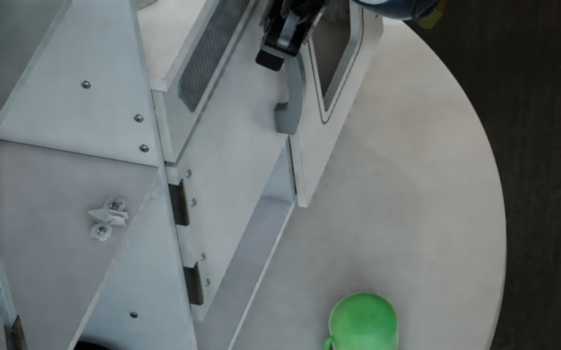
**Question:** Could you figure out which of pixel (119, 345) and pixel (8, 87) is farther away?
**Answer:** pixel (119, 345)

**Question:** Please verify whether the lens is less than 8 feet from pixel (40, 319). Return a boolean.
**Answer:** true

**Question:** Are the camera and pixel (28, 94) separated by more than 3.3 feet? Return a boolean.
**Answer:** true

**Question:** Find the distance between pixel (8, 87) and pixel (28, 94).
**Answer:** about 0.9 feet

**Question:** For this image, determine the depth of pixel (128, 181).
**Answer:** about 5.6 feet

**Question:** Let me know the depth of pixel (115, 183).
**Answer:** about 5.6 feet

